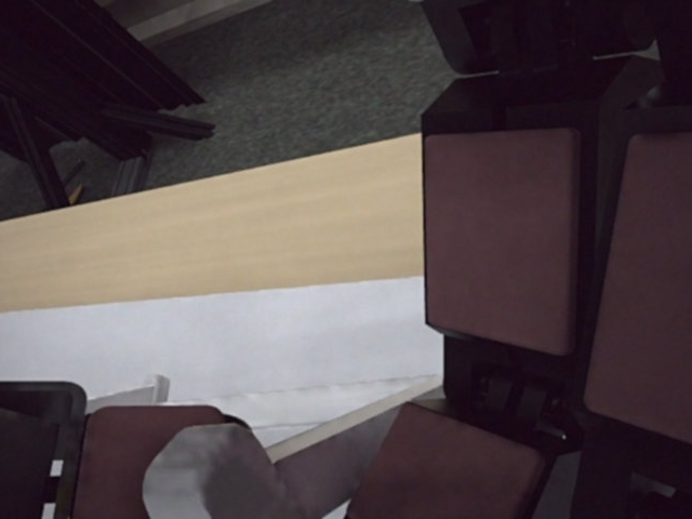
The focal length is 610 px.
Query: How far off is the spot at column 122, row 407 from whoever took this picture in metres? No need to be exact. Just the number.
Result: 0.09
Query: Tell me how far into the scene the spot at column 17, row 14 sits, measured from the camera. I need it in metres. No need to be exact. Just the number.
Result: 1.40
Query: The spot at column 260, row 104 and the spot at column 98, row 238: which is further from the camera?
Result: spot at column 260, row 104
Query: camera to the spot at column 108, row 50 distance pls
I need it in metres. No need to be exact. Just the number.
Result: 1.49
